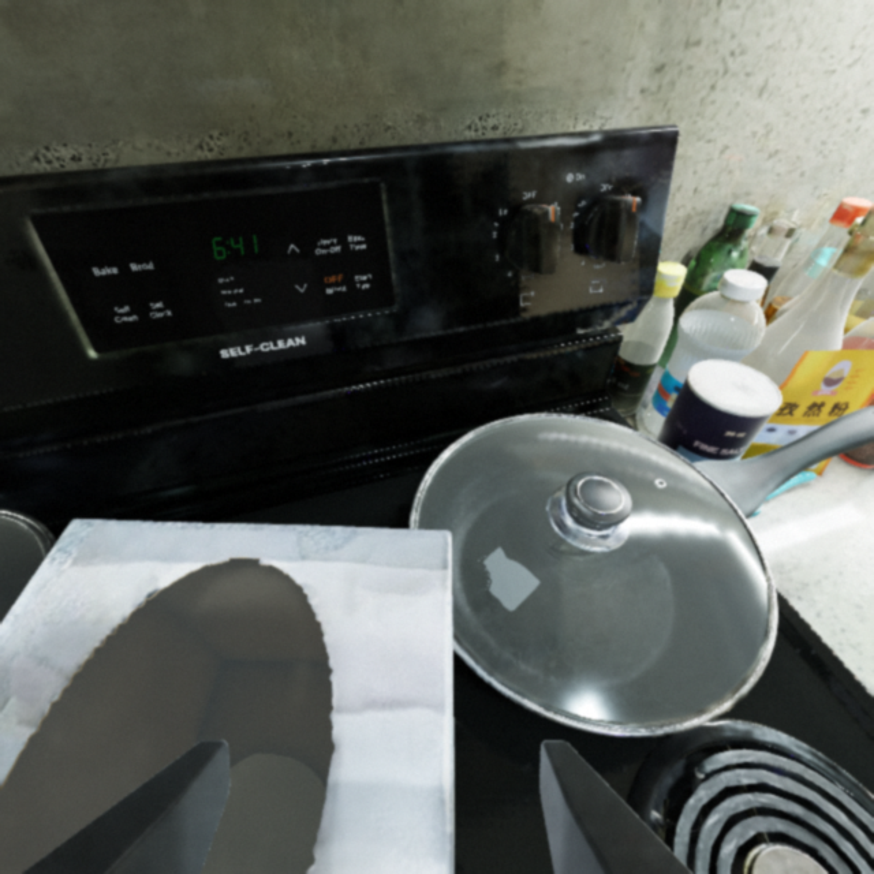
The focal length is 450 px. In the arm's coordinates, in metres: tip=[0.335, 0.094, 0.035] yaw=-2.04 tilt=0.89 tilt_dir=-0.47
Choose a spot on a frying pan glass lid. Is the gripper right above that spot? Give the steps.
Frying pan glass lid: pixel (622, 570)
Where the gripper would land: (391, 781)
Gap right in the picture ~ 0.134 m
Gap up in the picture ~ 0.134 m
Picture right, in the arm's axes = (cos(yaw), sin(yaw)) = (cos(-2.04), sin(-2.04)) = (-0.452, -0.892)
Picture up, in the arm's axes = (-sin(yaw), cos(yaw)) = (0.892, -0.452)
Move = gap right * picture right + gap up * picture up = 0.134 * (-0.452, -0.892) + 0.134 * (0.892, -0.452) = (0.059, -0.180) m
Goal = tip + move = (0.335, 0.094) + (0.059, -0.180) = (0.394, -0.086) m
Length of the move = sqrt(0.059**2 + (-0.180)**2) = 0.189 m
Lined up (within 0.02 m)? 0.189 >= 0.02, so no
